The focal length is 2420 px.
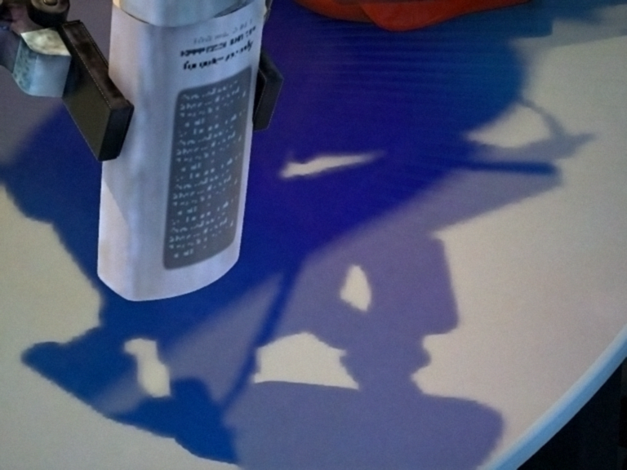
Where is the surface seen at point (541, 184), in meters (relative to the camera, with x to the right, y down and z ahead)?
(0.083, -0.018, 0.878)

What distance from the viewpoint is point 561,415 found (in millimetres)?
759

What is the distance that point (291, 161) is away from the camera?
896 millimetres

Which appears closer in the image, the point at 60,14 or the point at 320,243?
the point at 60,14

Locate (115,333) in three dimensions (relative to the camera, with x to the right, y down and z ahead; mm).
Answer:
(-65, 32, 799)

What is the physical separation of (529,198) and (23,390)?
206mm

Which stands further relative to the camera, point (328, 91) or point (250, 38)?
point (328, 91)

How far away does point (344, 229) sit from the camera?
853 millimetres

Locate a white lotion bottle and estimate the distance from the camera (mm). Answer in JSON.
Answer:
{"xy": [189, 193], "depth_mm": 702}

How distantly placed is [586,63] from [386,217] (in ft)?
0.47

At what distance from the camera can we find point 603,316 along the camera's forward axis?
80.3 centimetres

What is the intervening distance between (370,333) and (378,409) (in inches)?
1.69

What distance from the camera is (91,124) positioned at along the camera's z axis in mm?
691

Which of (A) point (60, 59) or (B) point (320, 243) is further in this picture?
(B) point (320, 243)

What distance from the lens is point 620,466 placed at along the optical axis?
98.10 inches

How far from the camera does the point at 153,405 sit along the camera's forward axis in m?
0.76

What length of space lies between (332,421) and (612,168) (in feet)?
0.61

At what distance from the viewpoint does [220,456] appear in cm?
74.0
